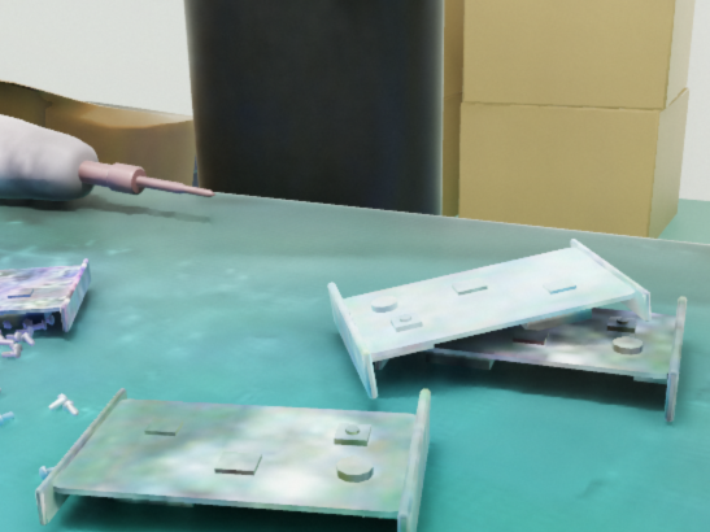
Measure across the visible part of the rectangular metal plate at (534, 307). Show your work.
Physical size ≈ 6.6 cm
Edge pixels: (344, 342), (643, 288)
Size in pixels = √((643 - 344)² + (342 - 288)²) = 304 px
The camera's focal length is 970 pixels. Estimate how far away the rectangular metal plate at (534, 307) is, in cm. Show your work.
Distance = focal length · physical size / size in pixels = 970 · 6.6 / 304 = 21.1 cm
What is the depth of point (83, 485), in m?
0.17
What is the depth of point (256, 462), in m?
0.17
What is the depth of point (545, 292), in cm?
21.8
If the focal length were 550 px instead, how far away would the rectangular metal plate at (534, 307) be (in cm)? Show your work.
Distance = focal length · physical size / size in pixels = 550 · 6.6 / 304 = 11.9 cm
